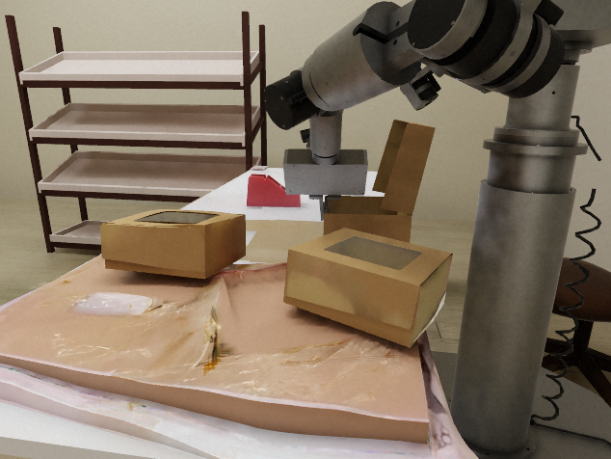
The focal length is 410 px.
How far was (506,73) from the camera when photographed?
0.39 meters

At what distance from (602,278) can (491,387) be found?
44.43 inches

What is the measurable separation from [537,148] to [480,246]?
8.08 inches

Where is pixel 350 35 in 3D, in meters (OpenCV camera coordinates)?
(0.047, -0.203, 0.419)

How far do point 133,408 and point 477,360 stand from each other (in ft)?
2.21

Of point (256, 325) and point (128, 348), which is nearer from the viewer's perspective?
point (128, 348)

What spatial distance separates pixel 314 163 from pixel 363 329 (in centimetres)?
33.6

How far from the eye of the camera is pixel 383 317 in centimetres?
43.3

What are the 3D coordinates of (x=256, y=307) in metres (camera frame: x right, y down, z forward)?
(-0.062, 0.099, 0.521)

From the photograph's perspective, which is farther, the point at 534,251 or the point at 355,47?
the point at 534,251

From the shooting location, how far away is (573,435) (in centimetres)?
90.3

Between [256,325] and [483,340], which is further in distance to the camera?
[483,340]

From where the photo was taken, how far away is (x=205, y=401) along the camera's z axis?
374 millimetres

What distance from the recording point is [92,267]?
63.9 centimetres

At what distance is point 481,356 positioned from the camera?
807 millimetres

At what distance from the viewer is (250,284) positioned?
58.8cm

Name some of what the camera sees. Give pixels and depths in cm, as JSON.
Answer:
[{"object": "red tape dispenser", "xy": [273, 193], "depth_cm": 116.8}, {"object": "closed brown window box", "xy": [169, 229], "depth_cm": 54.8}]

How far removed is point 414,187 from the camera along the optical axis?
718mm
